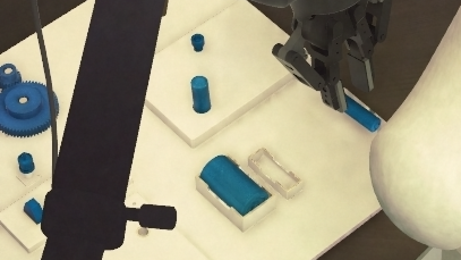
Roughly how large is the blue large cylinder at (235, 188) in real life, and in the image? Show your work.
Actual size ≈ 6.0 cm
Endpoints: (207, 163), (255, 206)
Apparent size = √((255 − 207)² + (206 − 163)²) = 64 px
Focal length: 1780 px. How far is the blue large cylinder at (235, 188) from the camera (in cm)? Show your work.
Depth = focal length × actual size ÷ apparent size = 1780 × 6.0 ÷ 64 = 166.9 cm
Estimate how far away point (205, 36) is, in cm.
171.8
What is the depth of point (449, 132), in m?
1.158
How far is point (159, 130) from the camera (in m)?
1.660
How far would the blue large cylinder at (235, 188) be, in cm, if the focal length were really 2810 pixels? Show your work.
Depth = focal length × actual size ÷ apparent size = 2810 × 6.0 ÷ 64 = 263.4 cm
